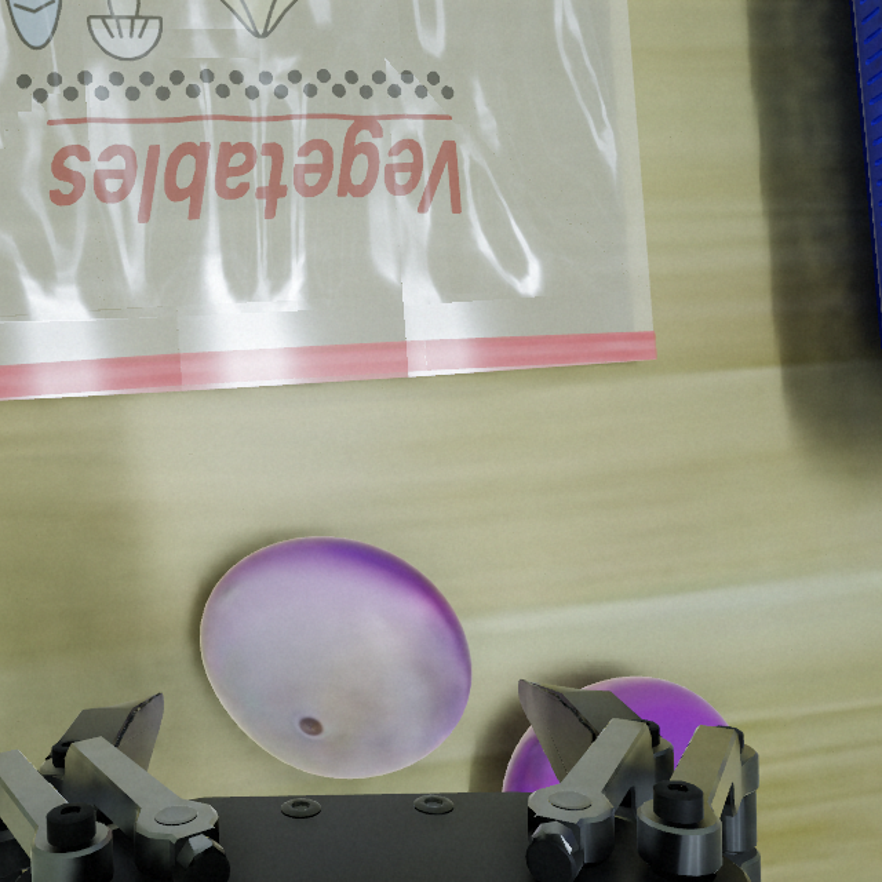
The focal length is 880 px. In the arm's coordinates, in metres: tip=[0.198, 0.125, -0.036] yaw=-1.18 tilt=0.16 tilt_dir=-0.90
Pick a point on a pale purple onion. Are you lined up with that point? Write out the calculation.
Pale purple onion: at (273, 645)
Spot straight below the gripper: (332, 678)
Error right in the image: about -0.016 m
Error up in the image: about 0.009 m
Image right, in the arm's axes = (cos(yaw), sin(yaw)) = (cos(-1.18), sin(-1.18)) = (0.381, -0.925)
Image up, in the arm's axes = (-sin(yaw), cos(yaw)) = (0.925, 0.381)
Move = error right * image right + error up * image up = -0.016 * (0.381, -0.925) + 0.009 * (0.925, 0.381) = (0.002, 0.018) m
Goal = tip + move = (0.198, 0.125) + (0.002, 0.018) = (0.200, 0.143) m
Length of the move = sqrt(0.002^2 + 0.018^2) = 0.018 m
Lined up (within 0.02 m)? 0.018 < 0.02, so yes
